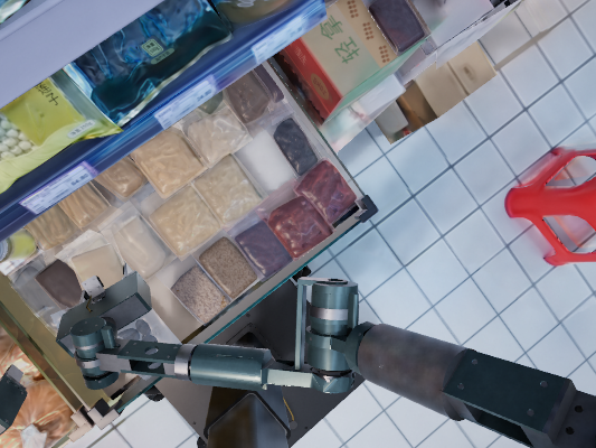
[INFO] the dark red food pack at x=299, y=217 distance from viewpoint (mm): 955
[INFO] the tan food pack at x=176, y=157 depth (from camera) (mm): 939
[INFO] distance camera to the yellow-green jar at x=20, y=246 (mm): 854
